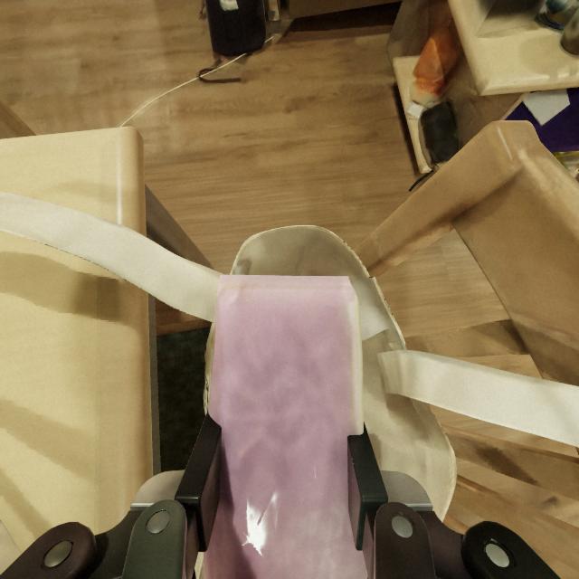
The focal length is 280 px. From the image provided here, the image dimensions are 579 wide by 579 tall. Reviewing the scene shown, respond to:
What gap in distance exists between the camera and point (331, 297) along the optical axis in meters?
0.100

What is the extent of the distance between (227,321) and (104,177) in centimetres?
23.3

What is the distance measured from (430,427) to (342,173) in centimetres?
108.6

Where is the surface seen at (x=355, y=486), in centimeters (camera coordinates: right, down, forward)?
(1.9, 5.6, 8.0)

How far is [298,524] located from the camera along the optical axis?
0.090 m

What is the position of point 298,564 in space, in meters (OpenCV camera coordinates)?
(0.003, 0.086, 0.089)

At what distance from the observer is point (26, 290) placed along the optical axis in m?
0.226

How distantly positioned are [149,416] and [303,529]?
18.0 cm

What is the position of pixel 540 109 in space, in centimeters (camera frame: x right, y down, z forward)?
(79.3, -57.0, 89.6)

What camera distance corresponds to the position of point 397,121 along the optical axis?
118.9 centimetres

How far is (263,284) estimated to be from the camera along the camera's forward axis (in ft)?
0.345

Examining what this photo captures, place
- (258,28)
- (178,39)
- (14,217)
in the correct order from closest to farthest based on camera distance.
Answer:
(14,217) → (258,28) → (178,39)

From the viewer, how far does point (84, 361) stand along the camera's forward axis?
215mm

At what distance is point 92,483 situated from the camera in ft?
0.647

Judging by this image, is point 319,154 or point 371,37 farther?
point 371,37

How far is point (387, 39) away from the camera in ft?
4.219

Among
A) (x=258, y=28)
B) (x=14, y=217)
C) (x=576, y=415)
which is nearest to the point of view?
(x=576, y=415)

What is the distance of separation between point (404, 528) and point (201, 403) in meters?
0.515

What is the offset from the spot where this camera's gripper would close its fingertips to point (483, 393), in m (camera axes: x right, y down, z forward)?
(0.098, -0.002, 0.026)

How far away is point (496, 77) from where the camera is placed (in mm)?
693

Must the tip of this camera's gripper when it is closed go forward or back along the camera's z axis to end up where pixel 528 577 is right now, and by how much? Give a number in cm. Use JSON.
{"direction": "back", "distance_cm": 5.8}

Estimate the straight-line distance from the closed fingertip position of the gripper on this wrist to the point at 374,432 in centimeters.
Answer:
19.1

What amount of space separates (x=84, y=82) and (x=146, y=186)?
1.363 meters

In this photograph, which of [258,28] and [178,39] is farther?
[178,39]

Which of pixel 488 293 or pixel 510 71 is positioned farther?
pixel 488 293

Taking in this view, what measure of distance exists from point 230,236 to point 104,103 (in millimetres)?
807

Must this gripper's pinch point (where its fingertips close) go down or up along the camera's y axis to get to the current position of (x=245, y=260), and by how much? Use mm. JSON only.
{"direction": "up", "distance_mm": 77}
